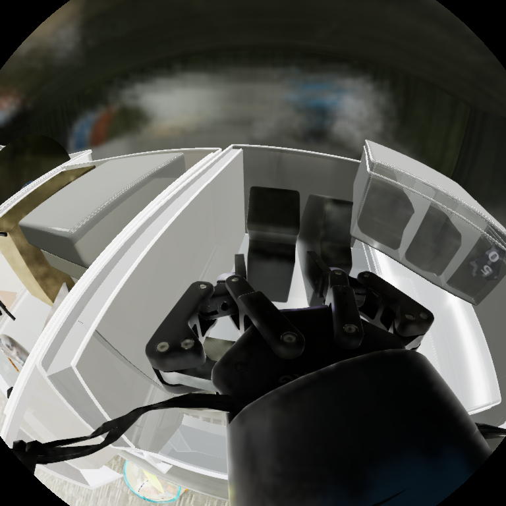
Sideways move to line up with the bin at 86,155, please. Measure in mm. -> 307 millimeters to the left.
Tell me the distance between the camera and the bin at 86,155. Measure in mm. -> 283 millimeters.
Relative to where the hand is now, is point 44,151 left or right? -> Left.
From fingertips to point 245,68, what's the distance? Measure in mm. -> 222 millimeters.
How far above or below the gripper's pointing line does the bin at 86,155 sit in the in-hand camera? Measure in mm. -> 130 millimeters up.
How far ahead along the tool axis is point 44,151 from the TCP? Measure in mm. -> 117 millimeters.
teleop check: sideways distance from claw to point 327,131? Measure in mm. -> 78 millimeters to the right.
